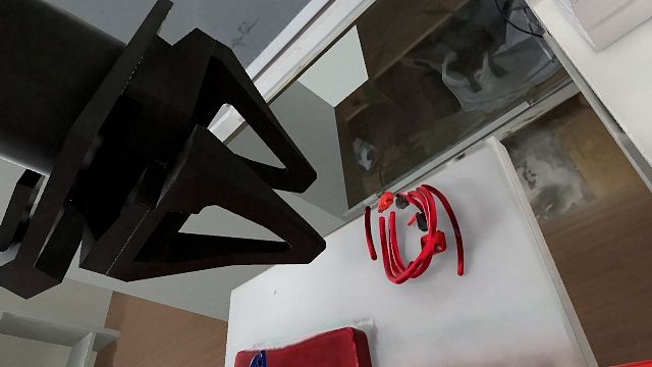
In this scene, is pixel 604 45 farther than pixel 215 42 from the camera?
Yes

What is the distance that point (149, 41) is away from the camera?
15.9 centimetres

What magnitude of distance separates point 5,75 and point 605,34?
0.428 m

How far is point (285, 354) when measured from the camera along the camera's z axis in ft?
0.990

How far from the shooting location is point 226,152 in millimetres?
146

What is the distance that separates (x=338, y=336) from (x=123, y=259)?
0.161 meters

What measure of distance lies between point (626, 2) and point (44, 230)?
42.6 centimetres

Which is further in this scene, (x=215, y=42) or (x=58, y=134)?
(x=215, y=42)

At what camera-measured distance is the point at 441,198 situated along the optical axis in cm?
25.8

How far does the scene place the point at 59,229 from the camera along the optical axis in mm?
210

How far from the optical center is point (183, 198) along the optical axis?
135 mm

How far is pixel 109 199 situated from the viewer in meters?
0.166

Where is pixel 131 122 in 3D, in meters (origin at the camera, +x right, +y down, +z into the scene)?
(-0.064, -0.020, 0.143)

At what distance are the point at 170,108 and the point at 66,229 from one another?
115mm

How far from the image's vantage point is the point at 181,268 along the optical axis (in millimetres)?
168

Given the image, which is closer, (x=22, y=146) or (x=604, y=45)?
(x=22, y=146)

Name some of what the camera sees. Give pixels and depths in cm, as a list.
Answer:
- red coil (423, 221): 26.5 cm

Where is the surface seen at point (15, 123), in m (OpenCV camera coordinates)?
(-0.096, -0.018, 0.135)
